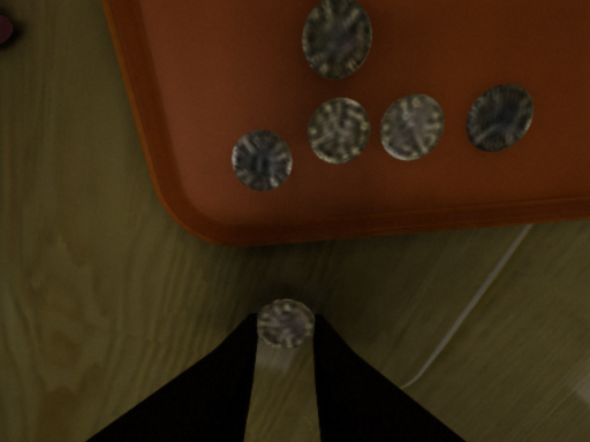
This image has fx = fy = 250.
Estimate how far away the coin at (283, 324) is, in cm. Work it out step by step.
True span ~ 2.4 cm
Opposite edges: (257, 324), (314, 324)
Span in pixels = 314 - 257 = 57 px
Depth = focal length * true span / span in pixels = 250 * 2.4 / 57 = 10.5 cm
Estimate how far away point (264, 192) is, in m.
0.11
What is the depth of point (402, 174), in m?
0.11
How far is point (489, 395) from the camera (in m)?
0.16
